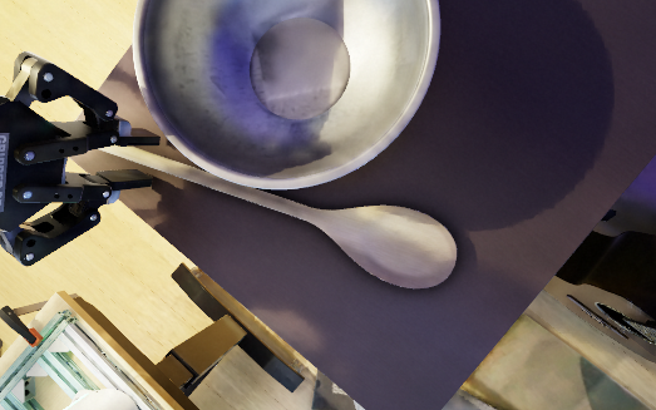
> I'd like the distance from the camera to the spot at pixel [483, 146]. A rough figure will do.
36 cm
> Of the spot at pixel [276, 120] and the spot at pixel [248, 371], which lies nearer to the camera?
the spot at pixel [276, 120]
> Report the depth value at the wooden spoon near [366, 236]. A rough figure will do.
36 cm
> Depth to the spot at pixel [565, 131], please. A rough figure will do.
36 cm
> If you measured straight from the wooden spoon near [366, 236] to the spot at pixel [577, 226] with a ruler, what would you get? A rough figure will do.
15 cm
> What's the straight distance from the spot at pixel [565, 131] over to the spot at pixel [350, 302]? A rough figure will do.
20 cm
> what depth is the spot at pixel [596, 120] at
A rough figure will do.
35 cm
